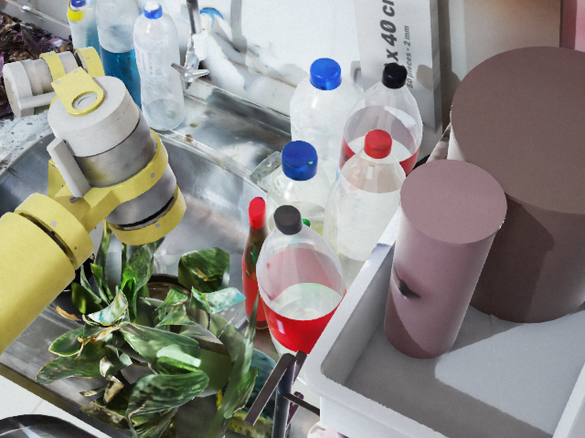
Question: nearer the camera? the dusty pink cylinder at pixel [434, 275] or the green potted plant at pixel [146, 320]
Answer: the dusty pink cylinder

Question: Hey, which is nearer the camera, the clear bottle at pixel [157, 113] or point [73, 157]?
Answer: point [73, 157]

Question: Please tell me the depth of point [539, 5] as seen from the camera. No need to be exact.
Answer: 128 centimeters

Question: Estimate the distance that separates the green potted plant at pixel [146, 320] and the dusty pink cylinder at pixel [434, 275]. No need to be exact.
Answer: 36 centimeters

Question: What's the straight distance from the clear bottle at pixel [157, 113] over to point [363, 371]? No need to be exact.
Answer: 61 centimeters

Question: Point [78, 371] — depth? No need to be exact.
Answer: 132 centimeters

